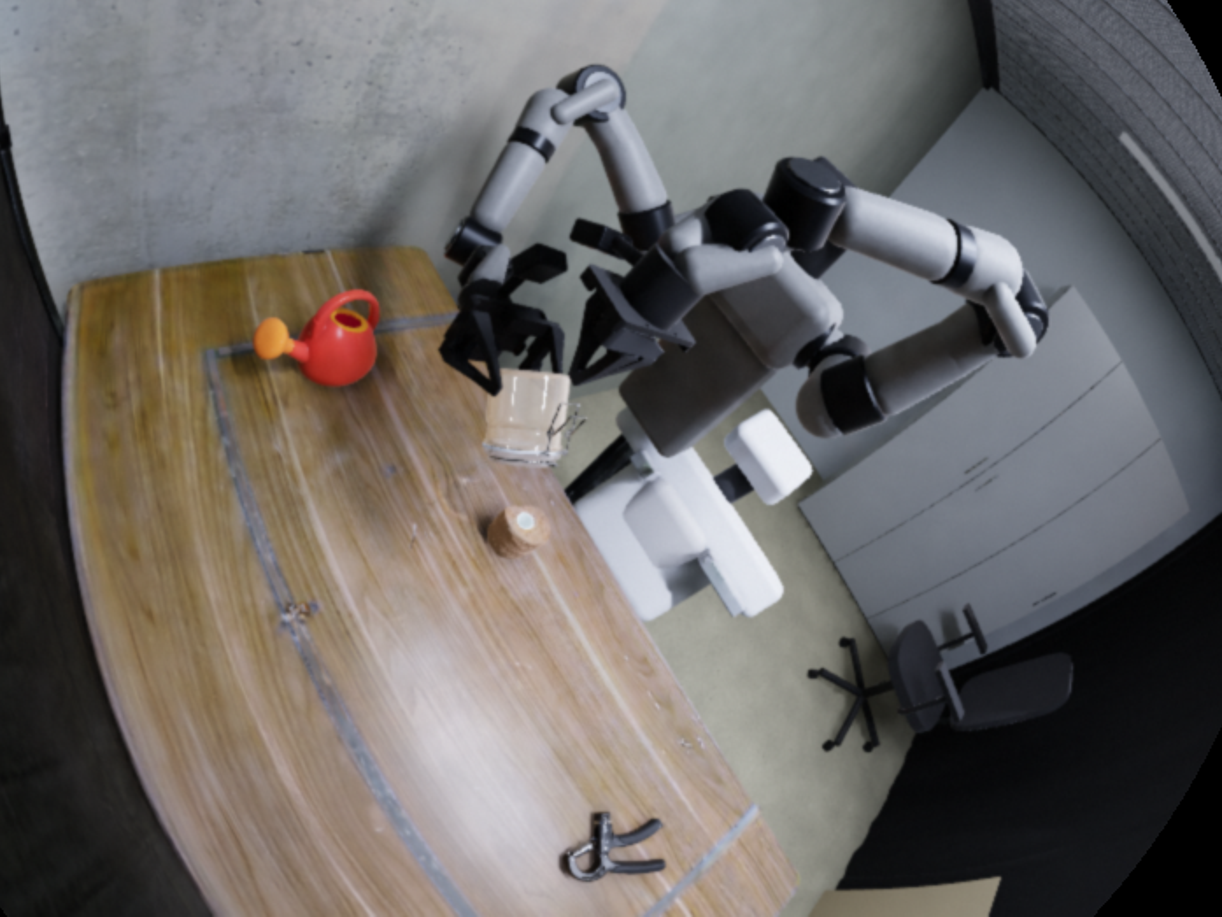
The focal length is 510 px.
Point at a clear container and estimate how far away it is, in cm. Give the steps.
Position in the image: (539, 419)
Edges: (529, 468), (541, 371)
Size in pixels = sqrt((541 - 529)^2 + (468 - 371)^2) = 98 px
Real size ≈ 9.0 cm
Distance = focal length * real size / size in pixels = 510 * 9.0 / 98 = 46.8 cm
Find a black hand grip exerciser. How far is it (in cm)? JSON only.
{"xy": [603, 849], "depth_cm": 48.9}
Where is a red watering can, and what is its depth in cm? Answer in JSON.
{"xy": [337, 358], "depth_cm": 70.5}
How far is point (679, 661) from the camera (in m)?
1.730
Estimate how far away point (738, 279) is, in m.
0.357
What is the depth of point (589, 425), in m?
2.247
